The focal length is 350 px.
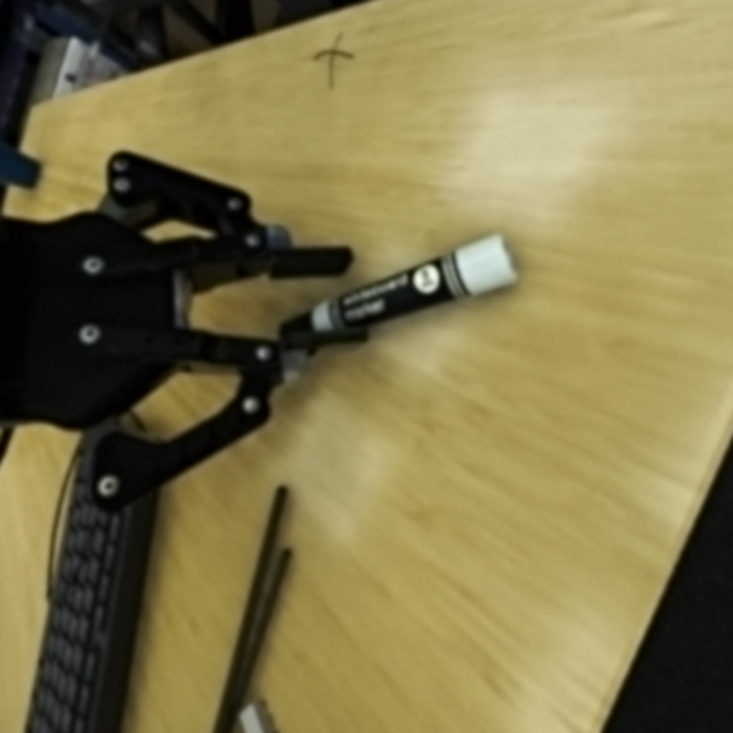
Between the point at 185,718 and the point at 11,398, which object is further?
the point at 185,718

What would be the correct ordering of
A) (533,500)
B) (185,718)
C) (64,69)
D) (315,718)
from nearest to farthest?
(533,500), (315,718), (185,718), (64,69)

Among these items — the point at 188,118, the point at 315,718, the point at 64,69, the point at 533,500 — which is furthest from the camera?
the point at 64,69

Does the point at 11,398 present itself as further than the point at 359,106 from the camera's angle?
No

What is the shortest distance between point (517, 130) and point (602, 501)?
0.456 feet

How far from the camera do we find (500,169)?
0.137 meters

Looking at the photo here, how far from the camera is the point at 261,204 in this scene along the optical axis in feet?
0.698

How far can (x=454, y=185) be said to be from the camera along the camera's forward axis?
147mm

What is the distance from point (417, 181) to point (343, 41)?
12.0 cm

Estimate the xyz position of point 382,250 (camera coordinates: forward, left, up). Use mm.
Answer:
(166, -6, 62)

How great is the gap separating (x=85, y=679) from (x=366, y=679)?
0.731 feet

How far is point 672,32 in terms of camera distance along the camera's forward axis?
4.31 inches

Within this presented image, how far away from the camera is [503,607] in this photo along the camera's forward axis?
0.466ft

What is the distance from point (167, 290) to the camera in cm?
12.0

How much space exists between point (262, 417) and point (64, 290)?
8.4 centimetres

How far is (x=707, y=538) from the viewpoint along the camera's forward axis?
2.196 ft

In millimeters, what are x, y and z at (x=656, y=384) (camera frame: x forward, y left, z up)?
(118, -87, -1)

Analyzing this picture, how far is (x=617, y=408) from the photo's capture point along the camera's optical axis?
123 mm

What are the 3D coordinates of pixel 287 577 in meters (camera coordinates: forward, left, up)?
(0.193, 0.044, -0.100)

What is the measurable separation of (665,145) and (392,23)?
15.2 centimetres

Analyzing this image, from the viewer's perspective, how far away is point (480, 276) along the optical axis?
0.126 m

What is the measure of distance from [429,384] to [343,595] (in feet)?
0.339

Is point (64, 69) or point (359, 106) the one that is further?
point (64, 69)
